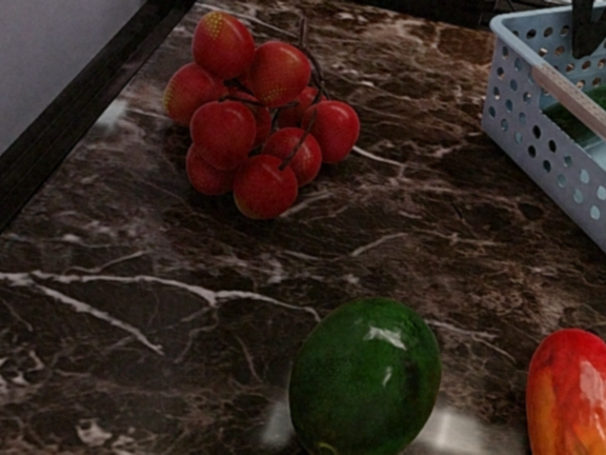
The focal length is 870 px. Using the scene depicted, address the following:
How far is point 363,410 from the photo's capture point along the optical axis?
1.171ft

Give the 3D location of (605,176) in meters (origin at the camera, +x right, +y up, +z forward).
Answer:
(0.177, 0.030, 0.507)

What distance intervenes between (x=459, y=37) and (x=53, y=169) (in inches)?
13.78

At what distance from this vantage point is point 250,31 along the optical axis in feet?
2.31

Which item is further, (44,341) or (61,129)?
(61,129)

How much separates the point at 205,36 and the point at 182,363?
19.1cm

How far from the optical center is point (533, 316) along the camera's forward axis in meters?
0.48

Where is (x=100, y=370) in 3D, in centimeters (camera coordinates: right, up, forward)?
(-9.8, -6.9, 42.6)

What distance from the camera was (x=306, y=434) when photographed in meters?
0.37

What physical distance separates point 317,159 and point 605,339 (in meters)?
0.20

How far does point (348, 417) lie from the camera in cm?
35.6

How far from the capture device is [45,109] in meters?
0.66

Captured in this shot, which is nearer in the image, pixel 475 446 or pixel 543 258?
pixel 475 446

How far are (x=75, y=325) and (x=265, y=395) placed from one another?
0.343ft

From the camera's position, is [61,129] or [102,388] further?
[61,129]

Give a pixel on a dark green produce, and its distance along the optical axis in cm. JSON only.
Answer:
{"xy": [363, 372], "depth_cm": 36.1}

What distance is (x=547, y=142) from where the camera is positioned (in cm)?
55.0

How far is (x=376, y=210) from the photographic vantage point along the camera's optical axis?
1.780 ft
